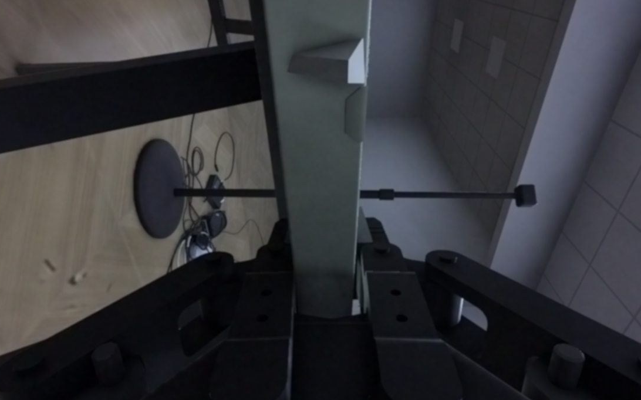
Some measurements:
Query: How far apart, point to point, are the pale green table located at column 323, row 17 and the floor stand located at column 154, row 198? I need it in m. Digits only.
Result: 1.555
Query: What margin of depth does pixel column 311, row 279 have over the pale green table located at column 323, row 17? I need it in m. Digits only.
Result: 0.039
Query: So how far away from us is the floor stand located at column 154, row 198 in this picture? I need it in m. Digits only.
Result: 1.454
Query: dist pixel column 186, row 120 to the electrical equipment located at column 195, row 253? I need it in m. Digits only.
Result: 0.684
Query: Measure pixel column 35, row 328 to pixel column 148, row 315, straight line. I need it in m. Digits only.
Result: 1.106
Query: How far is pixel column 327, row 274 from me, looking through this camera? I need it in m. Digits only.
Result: 0.088
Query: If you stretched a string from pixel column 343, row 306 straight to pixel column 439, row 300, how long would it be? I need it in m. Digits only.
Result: 0.029
